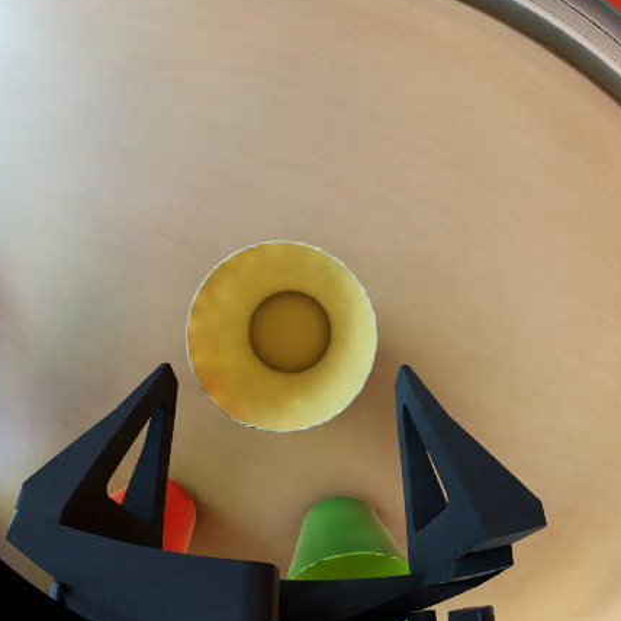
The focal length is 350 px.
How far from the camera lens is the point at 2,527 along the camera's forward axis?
0.208 m

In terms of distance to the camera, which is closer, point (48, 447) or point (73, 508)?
point (73, 508)

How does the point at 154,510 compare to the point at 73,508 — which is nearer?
the point at 73,508

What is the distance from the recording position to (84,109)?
0.222 meters

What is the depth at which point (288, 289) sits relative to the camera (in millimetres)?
212

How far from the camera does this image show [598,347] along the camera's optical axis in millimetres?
219

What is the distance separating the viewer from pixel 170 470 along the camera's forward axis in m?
0.214

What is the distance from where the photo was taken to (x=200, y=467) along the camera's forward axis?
21.4 centimetres

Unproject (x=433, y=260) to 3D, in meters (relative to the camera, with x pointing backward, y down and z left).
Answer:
(-0.220, -0.033, -0.080)

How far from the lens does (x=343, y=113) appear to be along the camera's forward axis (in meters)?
0.223

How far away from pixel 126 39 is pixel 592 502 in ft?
1.971

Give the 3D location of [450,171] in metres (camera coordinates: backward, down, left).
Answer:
(-0.222, -0.098, -0.098)

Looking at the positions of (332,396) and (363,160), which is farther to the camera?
(363,160)

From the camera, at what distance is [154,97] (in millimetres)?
222

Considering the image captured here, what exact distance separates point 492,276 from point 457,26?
0.235 m

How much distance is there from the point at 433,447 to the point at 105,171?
10.65 inches

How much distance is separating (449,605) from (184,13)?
57.3 cm
